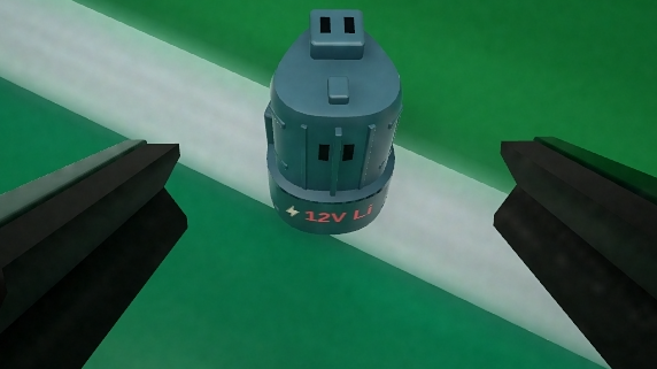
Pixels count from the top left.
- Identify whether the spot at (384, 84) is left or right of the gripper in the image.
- Right
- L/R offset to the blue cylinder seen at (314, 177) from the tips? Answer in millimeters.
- Left: 8 mm
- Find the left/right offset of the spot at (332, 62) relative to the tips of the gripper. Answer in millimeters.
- Left: 2 mm
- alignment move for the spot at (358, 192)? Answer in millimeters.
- Right: 7 mm; down: 17 mm
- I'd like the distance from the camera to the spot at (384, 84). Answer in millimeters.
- 144 mm
